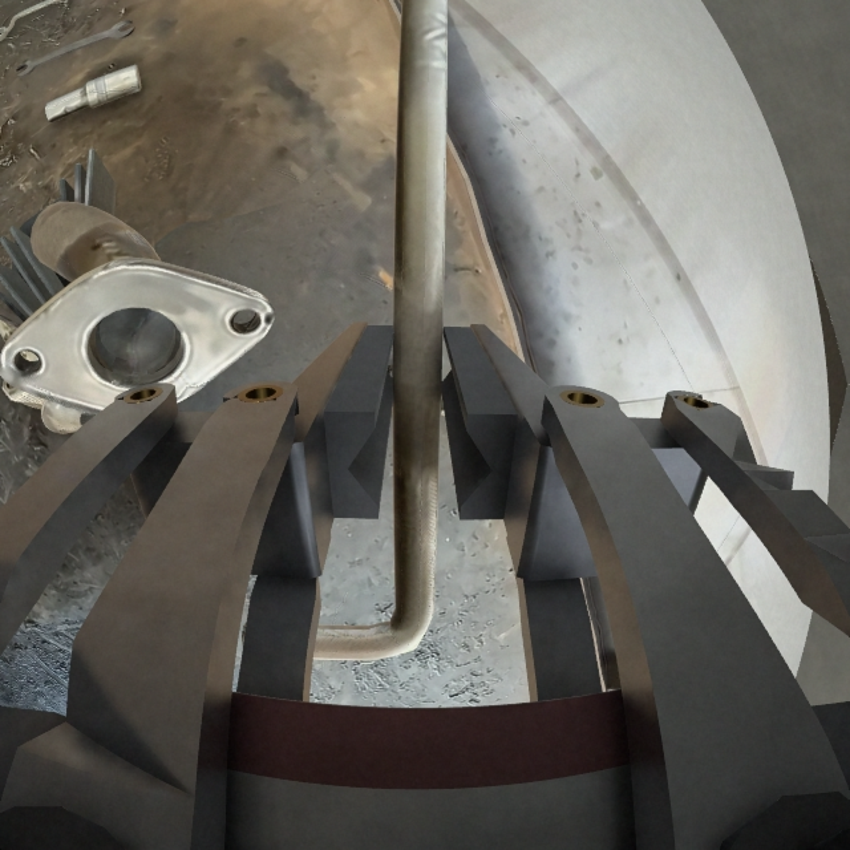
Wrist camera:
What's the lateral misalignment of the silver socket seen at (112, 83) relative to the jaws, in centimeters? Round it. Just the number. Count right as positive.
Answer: -22
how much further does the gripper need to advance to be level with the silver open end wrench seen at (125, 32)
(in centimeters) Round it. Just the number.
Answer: 19
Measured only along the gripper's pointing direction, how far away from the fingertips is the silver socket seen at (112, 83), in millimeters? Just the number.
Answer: 155
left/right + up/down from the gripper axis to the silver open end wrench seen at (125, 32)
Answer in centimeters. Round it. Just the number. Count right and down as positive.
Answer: [-24, -25]
